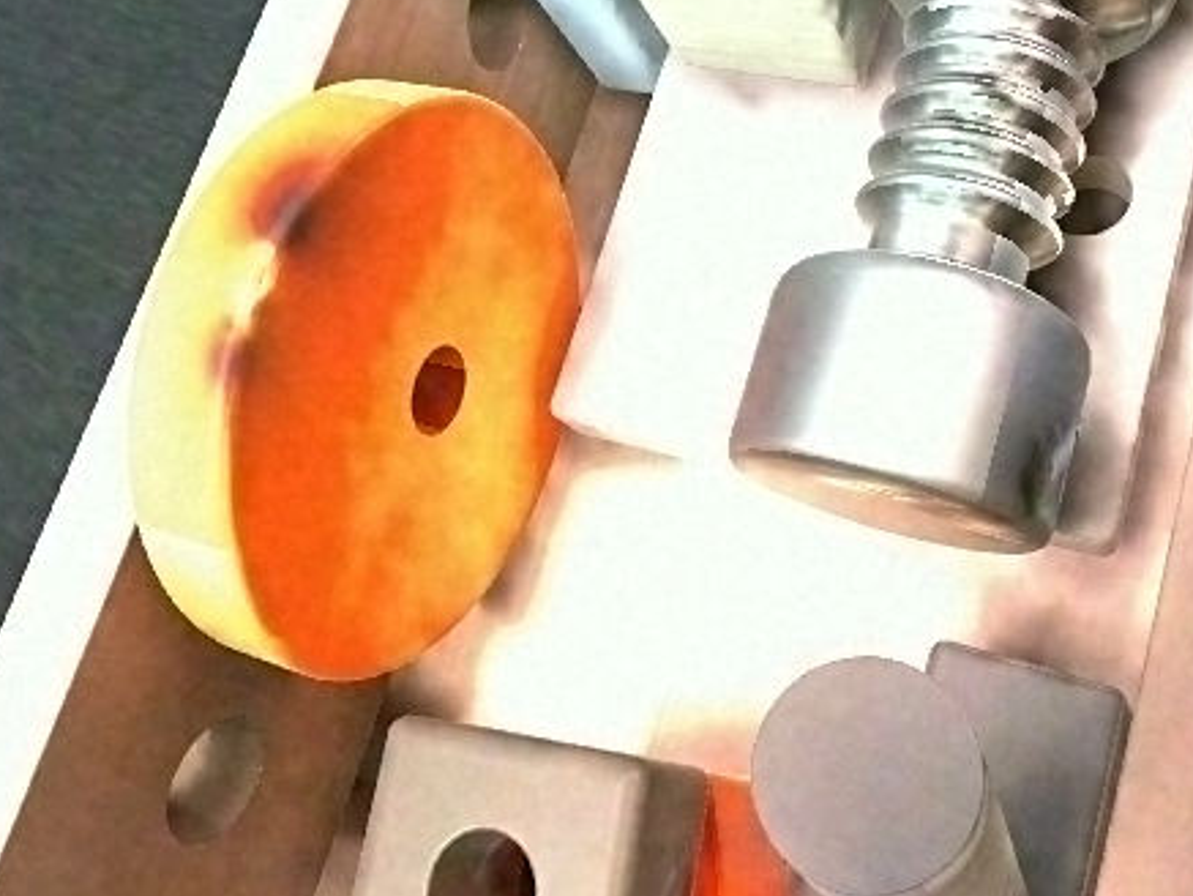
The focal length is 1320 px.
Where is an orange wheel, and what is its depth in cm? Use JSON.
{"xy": [435, 230], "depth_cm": 15.3}
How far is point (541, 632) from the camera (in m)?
0.183
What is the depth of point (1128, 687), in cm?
15.5
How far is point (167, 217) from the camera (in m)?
0.254
